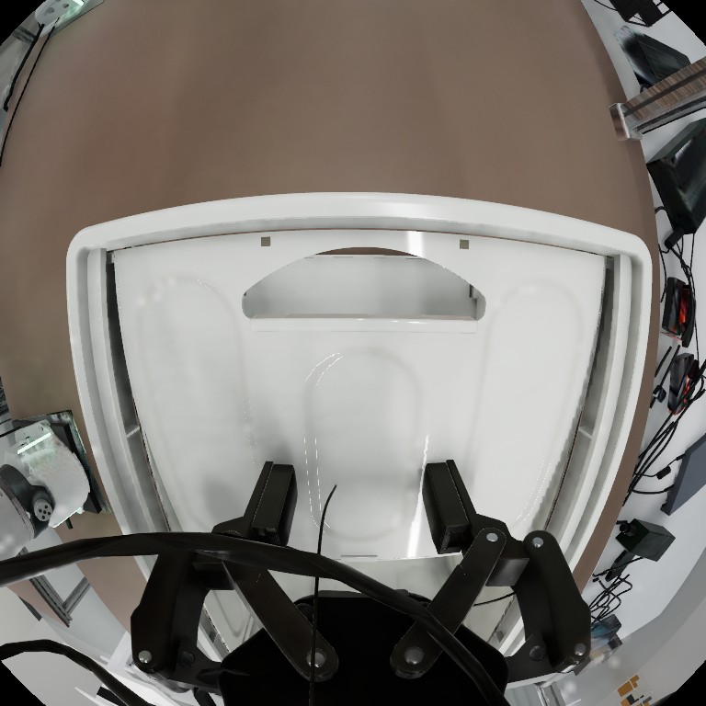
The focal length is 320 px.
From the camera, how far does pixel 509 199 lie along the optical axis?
317 millimetres

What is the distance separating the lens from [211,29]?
0.261 meters

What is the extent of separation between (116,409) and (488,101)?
18.63 inches

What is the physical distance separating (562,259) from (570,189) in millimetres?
308

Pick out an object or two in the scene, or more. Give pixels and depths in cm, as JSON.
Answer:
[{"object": "big adapter", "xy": [646, 534], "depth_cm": 36.6}, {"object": "blue-grey square slab", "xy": [692, 484], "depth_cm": 38.0}]

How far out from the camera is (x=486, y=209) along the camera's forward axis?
102mm

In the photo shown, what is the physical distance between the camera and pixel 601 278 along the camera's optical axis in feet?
0.414

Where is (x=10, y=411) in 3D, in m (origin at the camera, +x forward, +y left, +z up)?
(0.378, 0.692, -0.118)

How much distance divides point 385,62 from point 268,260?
0.362 m

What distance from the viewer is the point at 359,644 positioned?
65 millimetres

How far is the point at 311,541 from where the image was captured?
0.179 meters

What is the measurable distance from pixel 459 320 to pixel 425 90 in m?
0.341

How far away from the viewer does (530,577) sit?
3.41 inches

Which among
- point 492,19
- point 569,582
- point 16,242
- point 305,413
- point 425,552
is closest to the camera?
point 569,582

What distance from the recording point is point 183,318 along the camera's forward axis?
136mm

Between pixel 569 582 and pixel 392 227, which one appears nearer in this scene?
pixel 569 582

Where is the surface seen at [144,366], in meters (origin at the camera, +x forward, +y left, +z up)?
(0.142, 0.107, -0.007)

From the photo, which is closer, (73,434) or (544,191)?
(544,191)
